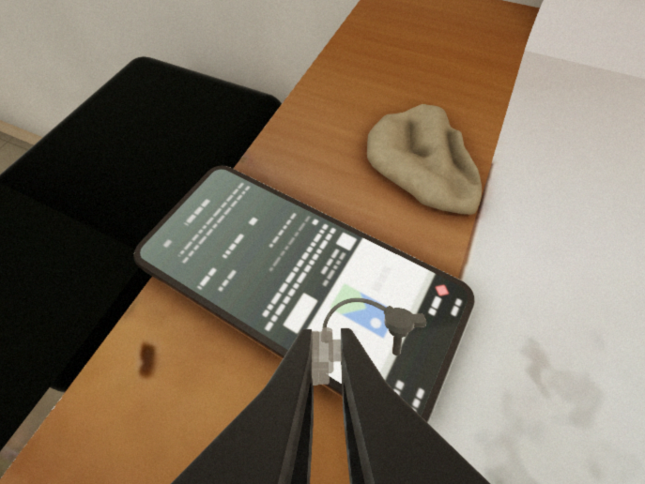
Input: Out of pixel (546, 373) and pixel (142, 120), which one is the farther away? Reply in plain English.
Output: I think pixel (142, 120).
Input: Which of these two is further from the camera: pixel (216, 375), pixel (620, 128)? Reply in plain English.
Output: Pixel (620, 128) is the more distant one.
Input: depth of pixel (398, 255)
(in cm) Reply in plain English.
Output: That's 17.5 cm.
